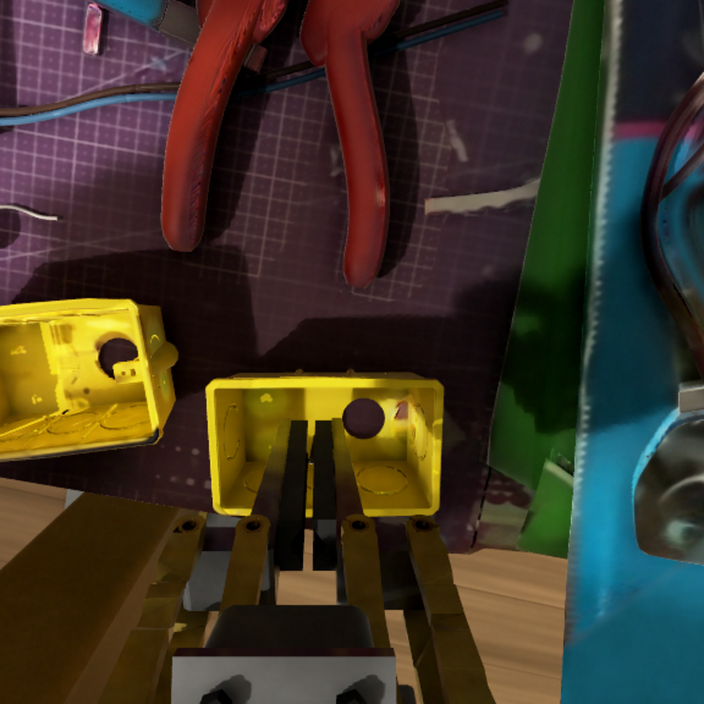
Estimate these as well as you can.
Which one is closer to the fingertips here, the yellow box near [43, 355] or the blue wire near [141, 98]?
Answer: It would be the yellow box.
How far away from the viewer does the red handled pliers near [355, 28] sit?
Answer: 195 mm, roughly.
Does the red handled pliers near [355, 28] lie left or right of the jaws?
Answer: For the red handled pliers near [355, 28], it's right.
Looking at the wrist camera feed, what's the up/down separation between the red handled pliers near [355, 28] and the gripper's pointing line?
Answer: A correction of 171 mm up.
